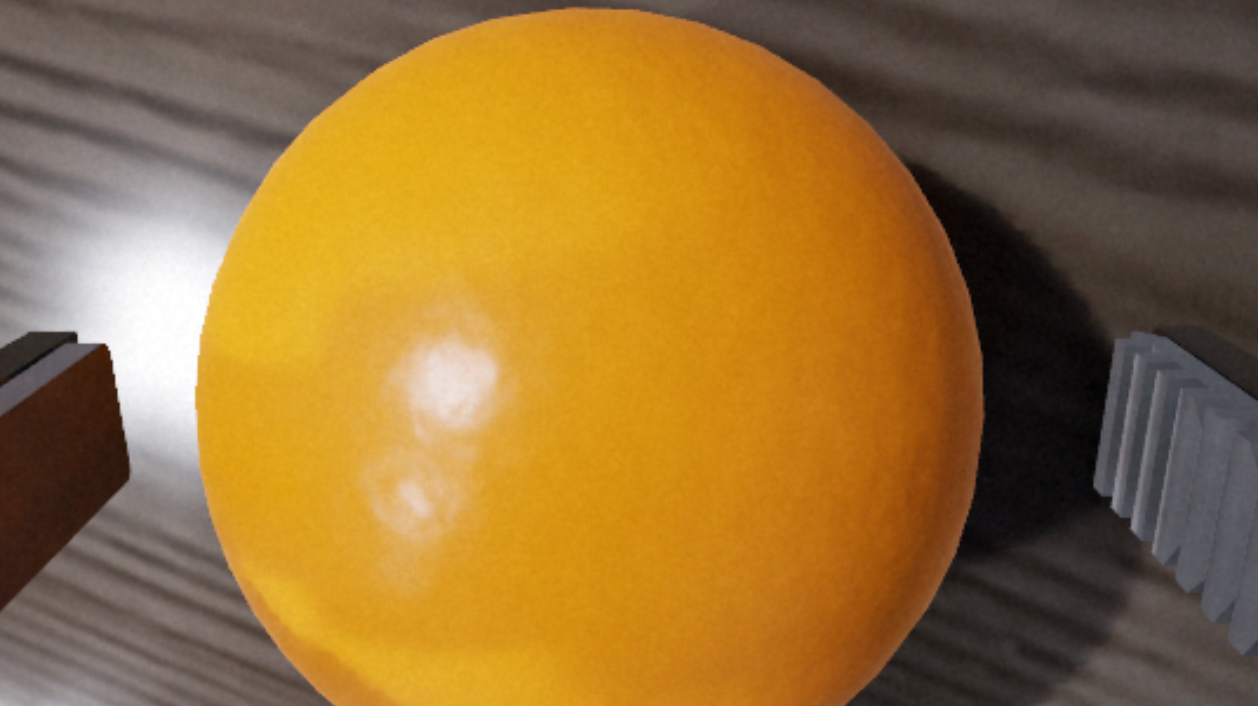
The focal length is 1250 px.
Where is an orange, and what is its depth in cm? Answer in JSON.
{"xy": [600, 314], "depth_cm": 6.7}
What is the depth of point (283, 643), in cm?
8.4
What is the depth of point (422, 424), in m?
0.07
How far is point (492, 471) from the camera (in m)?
0.07
